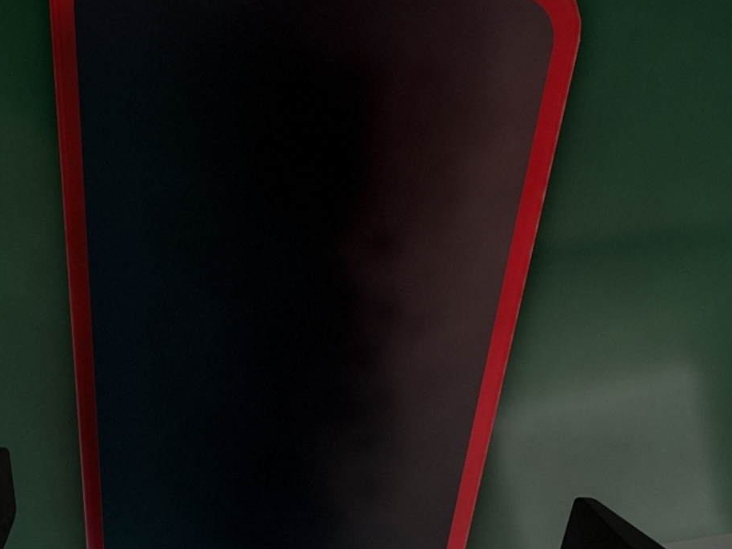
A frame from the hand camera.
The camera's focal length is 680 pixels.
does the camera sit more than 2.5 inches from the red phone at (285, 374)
Yes
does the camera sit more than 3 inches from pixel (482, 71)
Yes
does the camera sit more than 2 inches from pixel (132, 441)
Yes
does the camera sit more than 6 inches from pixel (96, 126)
No
